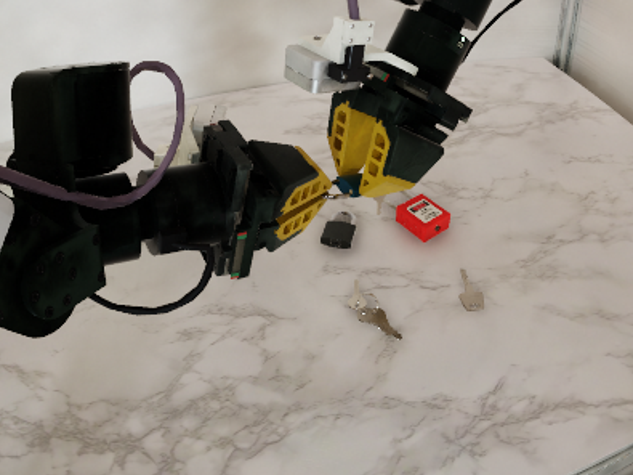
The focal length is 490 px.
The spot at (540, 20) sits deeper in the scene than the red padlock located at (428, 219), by 315 mm.
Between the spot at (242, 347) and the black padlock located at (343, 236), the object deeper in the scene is the black padlock located at (343, 236).
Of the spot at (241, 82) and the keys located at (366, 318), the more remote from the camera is the spot at (241, 82).
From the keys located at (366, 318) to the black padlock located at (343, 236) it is 99 mm.
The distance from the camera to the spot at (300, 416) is 368 mm.
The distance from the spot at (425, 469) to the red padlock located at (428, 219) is 257 mm.
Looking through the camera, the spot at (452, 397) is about 371 mm away.
